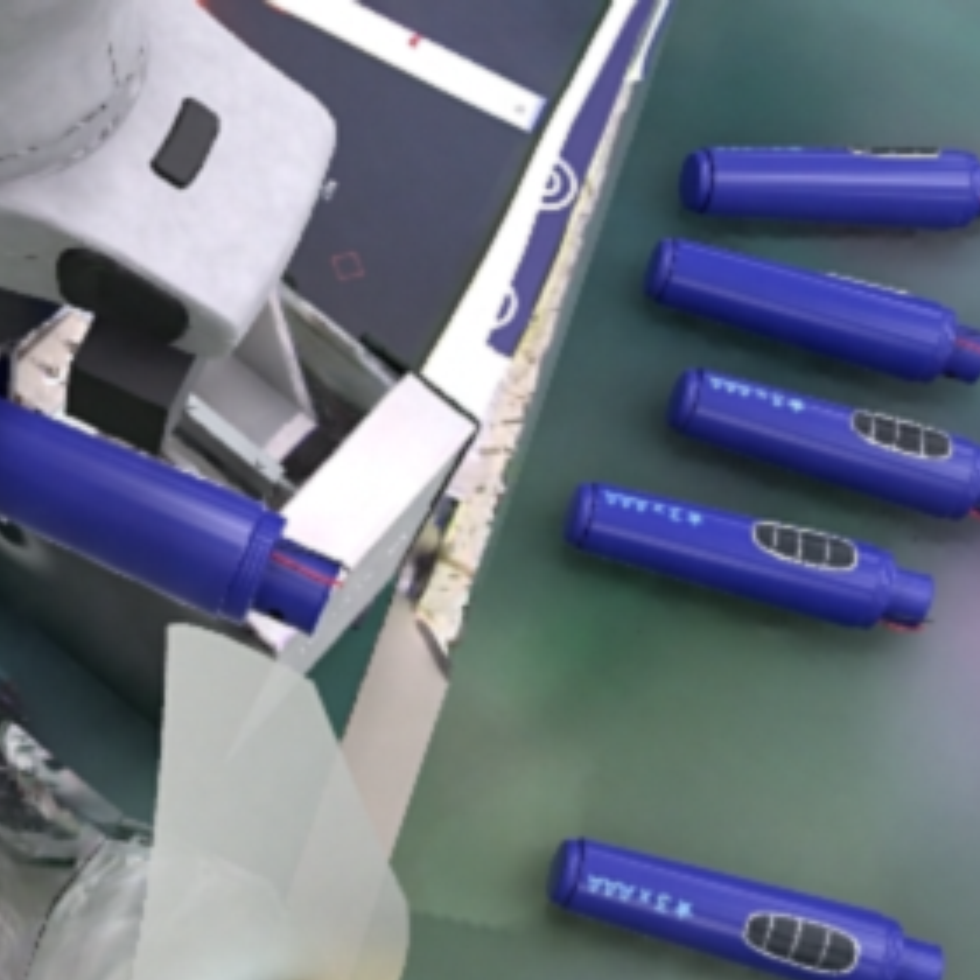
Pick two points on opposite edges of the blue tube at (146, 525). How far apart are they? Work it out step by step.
True span ≈ 3.9 cm
Edge pixels: (123, 576), (174, 465)
Span in the image = √((174 - 123)² + (576 - 465)²) = 122 px
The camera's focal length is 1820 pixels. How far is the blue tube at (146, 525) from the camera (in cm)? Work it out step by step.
Distance from the camera = focal length × true span / span in the image = 1820 × 3.9 / 122 = 58.2 cm
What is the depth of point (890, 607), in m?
0.839
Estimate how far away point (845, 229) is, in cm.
93.9
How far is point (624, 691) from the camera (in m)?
0.832
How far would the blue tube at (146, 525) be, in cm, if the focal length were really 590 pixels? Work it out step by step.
Distance from the camera = focal length × true span / span in the image = 590 × 3.9 / 122 = 18.9 cm
